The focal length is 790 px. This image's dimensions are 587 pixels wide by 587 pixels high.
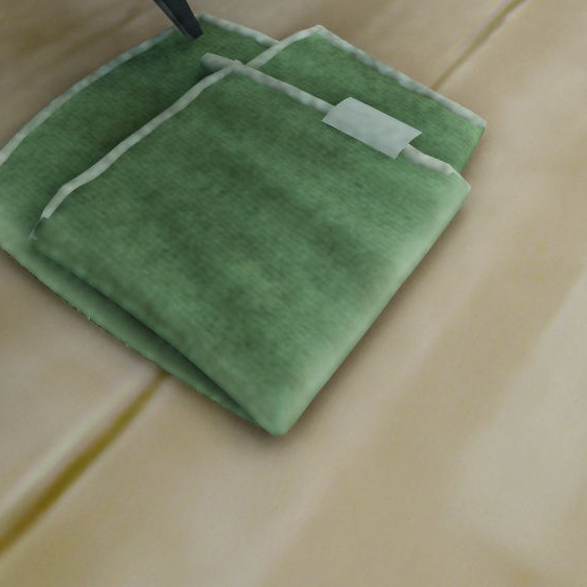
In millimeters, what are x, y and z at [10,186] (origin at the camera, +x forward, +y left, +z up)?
(202, 72, 27)

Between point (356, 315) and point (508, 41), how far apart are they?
12.7 cm

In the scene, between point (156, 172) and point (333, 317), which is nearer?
point (333, 317)

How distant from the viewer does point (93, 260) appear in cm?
18.1

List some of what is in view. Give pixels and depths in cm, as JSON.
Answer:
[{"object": "green cloth", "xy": [263, 208], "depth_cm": 19.2}]

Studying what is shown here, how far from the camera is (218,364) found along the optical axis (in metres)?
0.167

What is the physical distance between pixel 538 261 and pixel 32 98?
0.486ft

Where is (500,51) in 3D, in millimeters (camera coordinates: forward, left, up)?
(246, -66, 77)

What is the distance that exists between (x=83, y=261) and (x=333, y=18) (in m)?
0.126

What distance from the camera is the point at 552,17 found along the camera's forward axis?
258 millimetres

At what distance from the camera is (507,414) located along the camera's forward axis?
0.171 m

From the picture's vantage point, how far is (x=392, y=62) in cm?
24.2

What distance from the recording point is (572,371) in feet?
0.581

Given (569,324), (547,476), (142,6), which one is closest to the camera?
(547,476)

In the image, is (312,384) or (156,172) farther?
(156,172)

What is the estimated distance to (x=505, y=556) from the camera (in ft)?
0.500

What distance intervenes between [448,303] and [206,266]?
0.058 metres

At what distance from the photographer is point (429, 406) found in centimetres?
17.1
